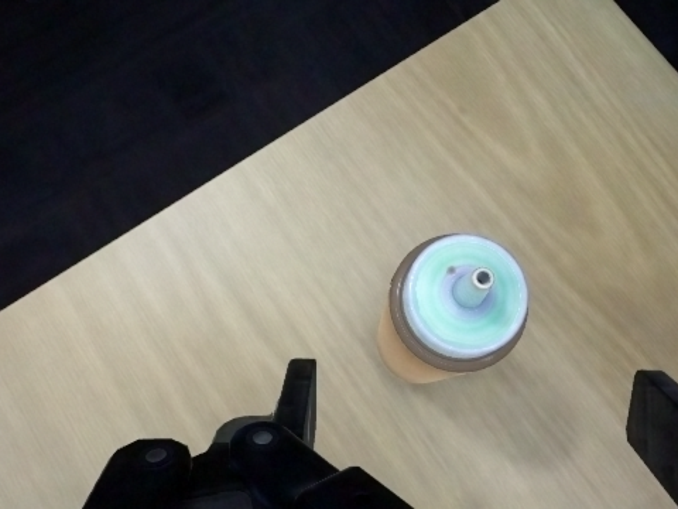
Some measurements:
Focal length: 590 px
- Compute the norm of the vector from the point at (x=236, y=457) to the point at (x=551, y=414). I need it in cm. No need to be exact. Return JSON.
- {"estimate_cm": 26}
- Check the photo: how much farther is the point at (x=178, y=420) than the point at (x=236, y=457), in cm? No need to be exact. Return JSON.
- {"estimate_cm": 22}
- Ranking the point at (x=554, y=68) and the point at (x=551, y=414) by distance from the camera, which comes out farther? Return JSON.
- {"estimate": "point at (x=554, y=68)"}
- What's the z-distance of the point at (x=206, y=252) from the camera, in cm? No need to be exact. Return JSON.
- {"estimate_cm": 35}
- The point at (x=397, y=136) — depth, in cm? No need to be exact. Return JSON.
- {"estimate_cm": 36}
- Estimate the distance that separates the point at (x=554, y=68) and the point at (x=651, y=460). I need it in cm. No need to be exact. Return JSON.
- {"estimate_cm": 29}
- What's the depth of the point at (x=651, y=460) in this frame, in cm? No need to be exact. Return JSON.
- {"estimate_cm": 14}
